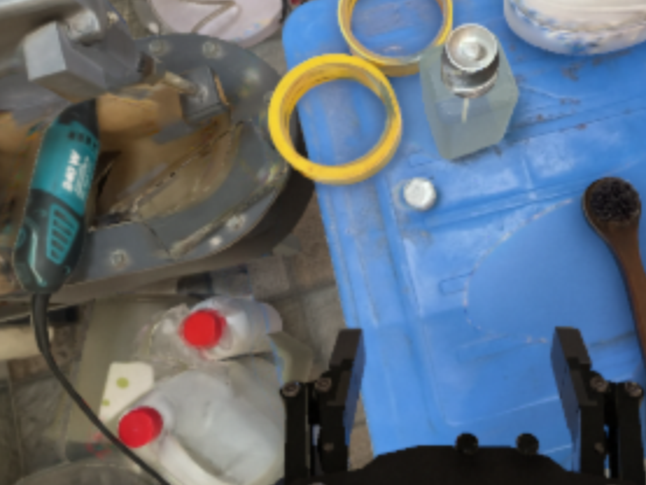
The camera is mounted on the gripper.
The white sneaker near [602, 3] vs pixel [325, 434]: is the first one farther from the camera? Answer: yes
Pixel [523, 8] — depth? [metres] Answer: I'd estimate 0.341 m.
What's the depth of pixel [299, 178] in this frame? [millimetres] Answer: I'd say 588 mm.
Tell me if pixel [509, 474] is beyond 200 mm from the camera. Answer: no
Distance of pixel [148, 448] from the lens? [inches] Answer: 27.4 in or so.
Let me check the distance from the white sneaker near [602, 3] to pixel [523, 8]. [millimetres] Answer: 57 mm or so.
